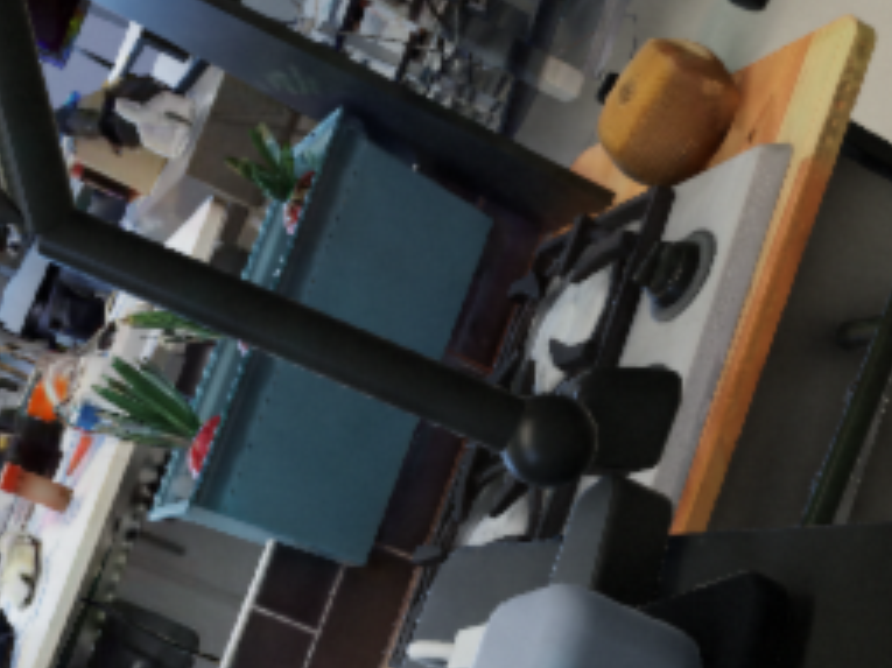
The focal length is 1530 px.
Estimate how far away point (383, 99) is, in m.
0.902
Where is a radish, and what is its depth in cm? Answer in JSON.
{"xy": [138, 396], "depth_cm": 92.5}
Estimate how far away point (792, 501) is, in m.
0.754
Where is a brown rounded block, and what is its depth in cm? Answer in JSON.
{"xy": [648, 113], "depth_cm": 81.4}
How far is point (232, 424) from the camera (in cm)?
89.7
